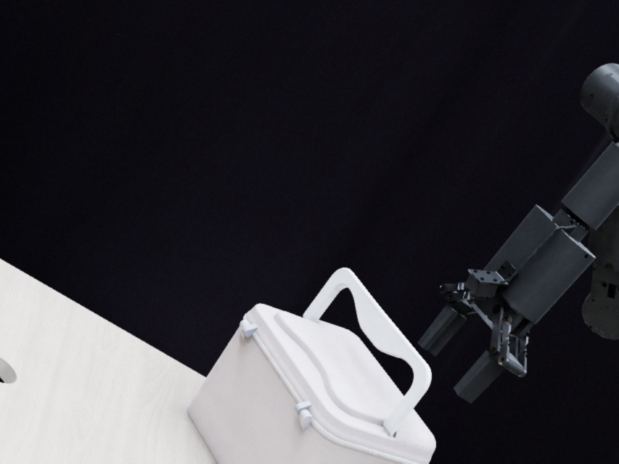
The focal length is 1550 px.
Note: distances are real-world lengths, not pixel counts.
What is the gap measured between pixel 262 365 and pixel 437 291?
116.0 cm

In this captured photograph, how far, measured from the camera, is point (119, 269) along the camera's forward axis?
8.776 feet

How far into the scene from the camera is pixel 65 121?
257.9cm

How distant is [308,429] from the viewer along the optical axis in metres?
1.50

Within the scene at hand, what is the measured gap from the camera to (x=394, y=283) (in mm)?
2692

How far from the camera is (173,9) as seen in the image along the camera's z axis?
2544 millimetres

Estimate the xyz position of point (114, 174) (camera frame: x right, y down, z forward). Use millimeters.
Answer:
(-329, -97, 2624)

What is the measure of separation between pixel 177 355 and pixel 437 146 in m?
0.58

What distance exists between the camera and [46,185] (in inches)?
102.68

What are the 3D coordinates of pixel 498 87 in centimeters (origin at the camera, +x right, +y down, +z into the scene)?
(31.6, -24.2, 259.6)

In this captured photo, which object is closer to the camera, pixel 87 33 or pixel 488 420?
pixel 87 33

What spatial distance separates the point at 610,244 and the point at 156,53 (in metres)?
1.09

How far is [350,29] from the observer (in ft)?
8.49

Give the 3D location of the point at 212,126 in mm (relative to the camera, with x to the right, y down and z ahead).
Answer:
(-164, -179, 2630)

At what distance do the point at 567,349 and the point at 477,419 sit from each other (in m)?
0.20

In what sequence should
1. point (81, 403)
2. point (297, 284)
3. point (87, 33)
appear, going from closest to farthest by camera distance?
point (81, 403)
point (87, 33)
point (297, 284)

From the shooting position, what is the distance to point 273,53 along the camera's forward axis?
2.61 meters

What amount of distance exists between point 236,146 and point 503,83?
463mm

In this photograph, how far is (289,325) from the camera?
63.15 inches

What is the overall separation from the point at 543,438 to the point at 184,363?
0.67m

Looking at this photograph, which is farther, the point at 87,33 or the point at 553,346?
the point at 553,346

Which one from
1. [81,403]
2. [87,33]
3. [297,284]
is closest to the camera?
[81,403]

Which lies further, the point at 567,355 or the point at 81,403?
the point at 567,355
